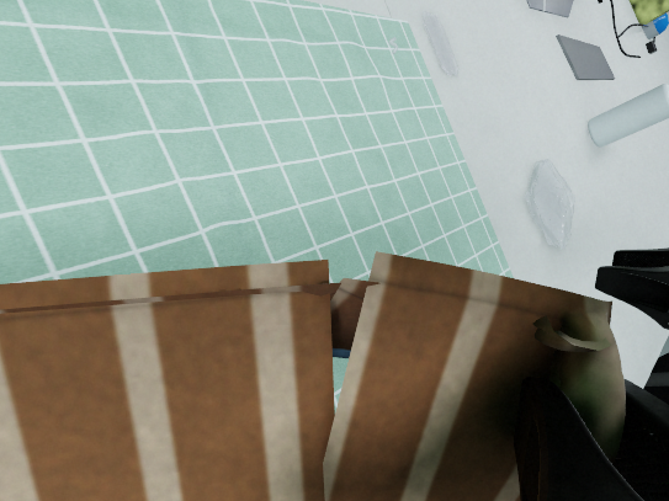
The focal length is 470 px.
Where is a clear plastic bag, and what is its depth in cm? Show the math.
Position in the image: (555, 212)
Edges: (533, 171), (571, 237)
Size in the image = sqrt((571 - 533)^2 + (237 - 171)^2) = 76 px
Actual size: about 12.3 cm
Distance = focal length * actual size / size in the image = 470 * 12.3 / 76 = 76.1 cm
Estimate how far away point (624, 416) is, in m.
0.101
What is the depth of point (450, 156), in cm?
60.4
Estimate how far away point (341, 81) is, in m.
0.491
